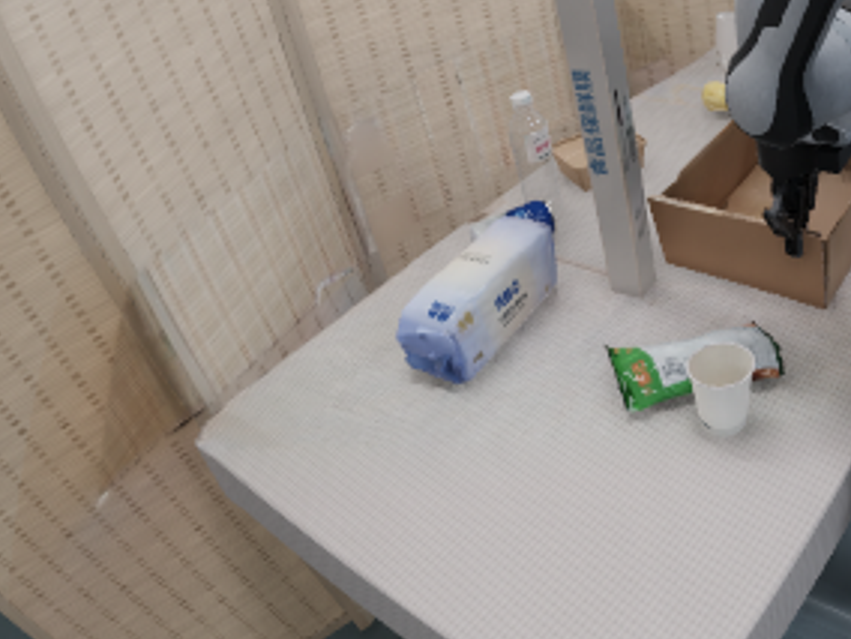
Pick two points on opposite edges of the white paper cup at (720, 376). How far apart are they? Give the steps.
Physical size ≈ 10.4 cm
Edge pixels: (720, 342), (720, 438)
Size in the image = 438 - 342 = 96 px
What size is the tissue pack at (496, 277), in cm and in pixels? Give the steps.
Physical size ≈ 25.7 cm
Edge pixels: (416, 368), (544, 223)
Size in the image = √((544 - 416)² + (368 - 223)²) = 193 px
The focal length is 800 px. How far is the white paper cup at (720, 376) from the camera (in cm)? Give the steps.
Distance = focal length · physical size / size in the image = 800 · 10.4 / 96 = 86.7 cm
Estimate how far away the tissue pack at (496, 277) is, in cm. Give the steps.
Distance = focal length · physical size / size in the image = 800 · 25.7 / 193 = 106.5 cm
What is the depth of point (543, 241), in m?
1.069
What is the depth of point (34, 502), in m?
1.011
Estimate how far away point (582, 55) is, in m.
0.873
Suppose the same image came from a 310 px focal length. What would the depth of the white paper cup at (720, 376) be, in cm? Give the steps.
Distance = focal length · physical size / size in the image = 310 · 10.4 / 96 = 33.6 cm
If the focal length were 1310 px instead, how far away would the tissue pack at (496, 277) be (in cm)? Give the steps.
Distance = focal length · physical size / size in the image = 1310 · 25.7 / 193 = 174.4 cm
